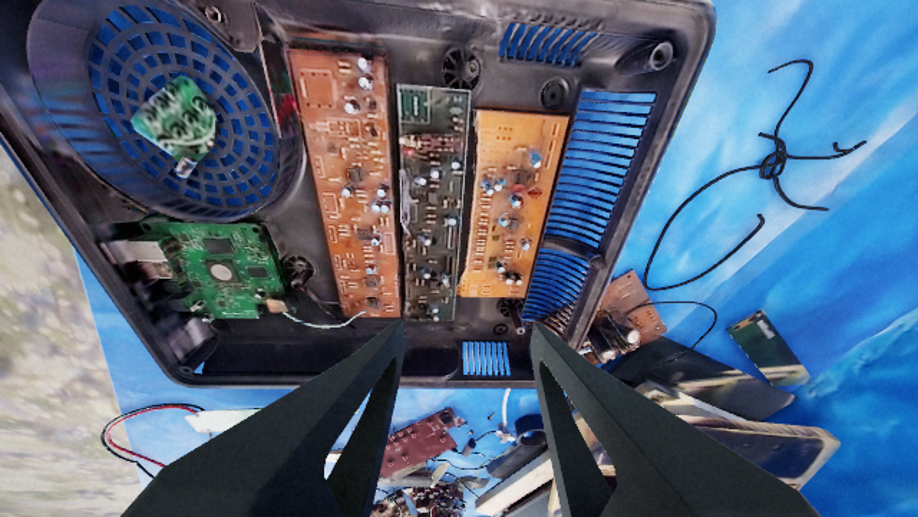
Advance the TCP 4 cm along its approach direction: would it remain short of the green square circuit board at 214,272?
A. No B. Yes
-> B
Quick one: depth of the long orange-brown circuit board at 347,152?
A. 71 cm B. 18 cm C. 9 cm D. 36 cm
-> B
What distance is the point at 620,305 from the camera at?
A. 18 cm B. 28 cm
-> B
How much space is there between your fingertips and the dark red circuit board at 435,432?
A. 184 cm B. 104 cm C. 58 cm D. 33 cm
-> D
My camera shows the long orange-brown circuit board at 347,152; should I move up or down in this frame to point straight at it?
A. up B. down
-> A
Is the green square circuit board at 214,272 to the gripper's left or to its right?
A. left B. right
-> A
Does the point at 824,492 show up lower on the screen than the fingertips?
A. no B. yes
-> B
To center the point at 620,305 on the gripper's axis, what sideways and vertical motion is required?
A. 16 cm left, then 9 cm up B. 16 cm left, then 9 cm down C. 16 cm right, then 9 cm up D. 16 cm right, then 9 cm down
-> D
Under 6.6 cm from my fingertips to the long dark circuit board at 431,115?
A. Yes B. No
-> B
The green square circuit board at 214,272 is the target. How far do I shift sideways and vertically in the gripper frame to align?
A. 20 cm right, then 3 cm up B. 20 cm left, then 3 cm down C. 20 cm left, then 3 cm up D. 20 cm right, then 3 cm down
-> B
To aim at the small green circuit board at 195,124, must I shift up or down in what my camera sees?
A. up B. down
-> A
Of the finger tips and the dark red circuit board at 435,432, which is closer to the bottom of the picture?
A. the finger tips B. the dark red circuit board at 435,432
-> B
